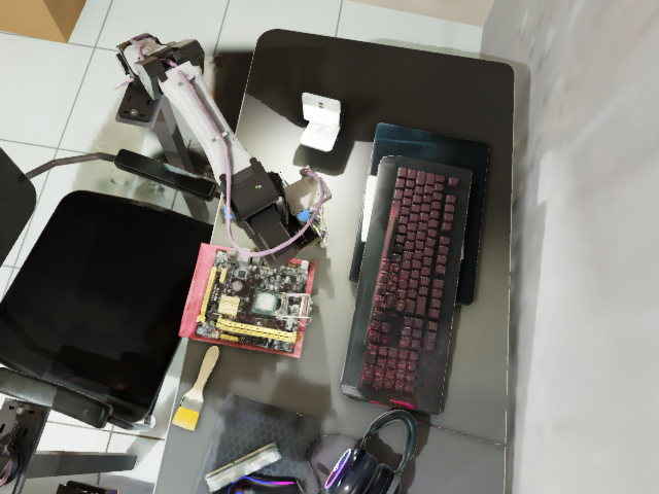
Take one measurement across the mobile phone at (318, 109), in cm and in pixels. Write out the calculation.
Actual size ≈ 7.4 cm
Edges: (302, 105), (339, 114)
Size in pixels = √((339 − 302)² + (114 − 105)²) = 38 px
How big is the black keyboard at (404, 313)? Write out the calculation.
Actual size ≈ 48.5 cm
Edges: (388, 406), (431, 161)
Size in pixels = √((431 − 388)² + (406 − 161)²) = 249 px
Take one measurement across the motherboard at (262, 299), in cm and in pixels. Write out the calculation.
Actual size ≈ 20.7 cm
Edges: (206, 288), (310, 310)
Size in pixels = √((310 − 206)² + (310 − 288)²) = 106 px
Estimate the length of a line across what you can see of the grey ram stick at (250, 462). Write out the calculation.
Actual size ≈ 13.1 cm
Edges: (208, 484), (277, 449)
Size in pixels = √((277 − 208)² + (484 − 449)²) = 77 px
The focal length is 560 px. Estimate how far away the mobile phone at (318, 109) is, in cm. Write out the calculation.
Depth = focal length × actual size / size in pixels = 560 × 7.4 / 38 = 109.1 cm
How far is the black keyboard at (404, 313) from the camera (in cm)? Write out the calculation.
Depth = focal length × actual size / size in pixels = 560 × 48.5 / 249 = 109.1 cm
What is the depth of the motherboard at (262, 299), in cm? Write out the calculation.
Depth = focal length × actual size / size in pixels = 560 × 20.7 / 106 = 109.4 cm
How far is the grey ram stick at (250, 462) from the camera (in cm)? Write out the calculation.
Depth = focal length × actual size / size in pixels = 560 × 13.1 / 77 = 95.3 cm
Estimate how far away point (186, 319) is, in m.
1.07
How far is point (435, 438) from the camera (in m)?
1.02
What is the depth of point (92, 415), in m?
1.13
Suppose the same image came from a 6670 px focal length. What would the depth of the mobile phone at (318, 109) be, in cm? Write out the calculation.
Depth = focal length × actual size / size in pixels = 6670 × 7.4 / 38 = 1298.9 cm
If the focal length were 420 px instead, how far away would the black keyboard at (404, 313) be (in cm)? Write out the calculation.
Depth = focal length × actual size / size in pixels = 420 × 48.5 / 249 = 81.8 cm
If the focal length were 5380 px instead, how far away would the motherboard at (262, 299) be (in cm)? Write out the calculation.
Depth = focal length × actual size / size in pixels = 5380 × 20.7 / 106 = 1050.6 cm
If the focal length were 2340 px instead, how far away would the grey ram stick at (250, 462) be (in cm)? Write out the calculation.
Depth = focal length × actual size / size in pixels = 2340 × 13.1 / 77 = 398.1 cm
